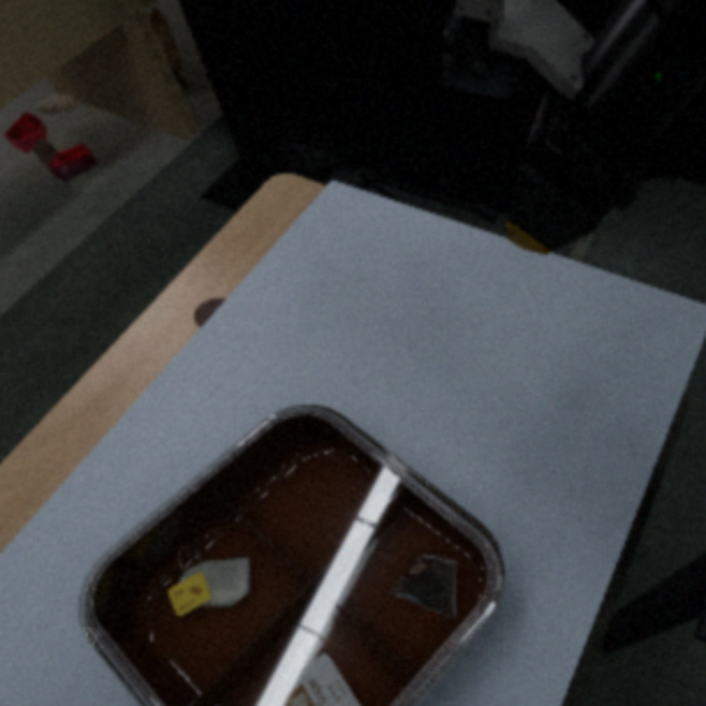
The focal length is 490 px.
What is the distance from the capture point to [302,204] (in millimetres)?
784

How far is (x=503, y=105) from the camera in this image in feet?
4.569

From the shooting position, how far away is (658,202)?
1.527 metres

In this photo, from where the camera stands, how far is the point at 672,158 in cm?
153.7

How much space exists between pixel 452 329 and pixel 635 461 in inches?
9.63

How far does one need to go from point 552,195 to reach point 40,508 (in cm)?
54.9

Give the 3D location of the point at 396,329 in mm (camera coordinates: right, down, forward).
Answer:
(62, -10, 583)

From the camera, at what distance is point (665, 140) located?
148.2 centimetres

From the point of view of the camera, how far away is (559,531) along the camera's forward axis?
390mm

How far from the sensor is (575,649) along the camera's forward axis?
0.320 metres

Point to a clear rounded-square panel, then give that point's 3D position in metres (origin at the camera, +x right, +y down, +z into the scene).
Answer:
(299, 628), at (-0.036, 0.199, 0.319)

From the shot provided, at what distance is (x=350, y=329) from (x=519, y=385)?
7.92 inches

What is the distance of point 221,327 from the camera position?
63.3 cm

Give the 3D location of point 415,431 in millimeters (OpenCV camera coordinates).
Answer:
(71, 88, 491)
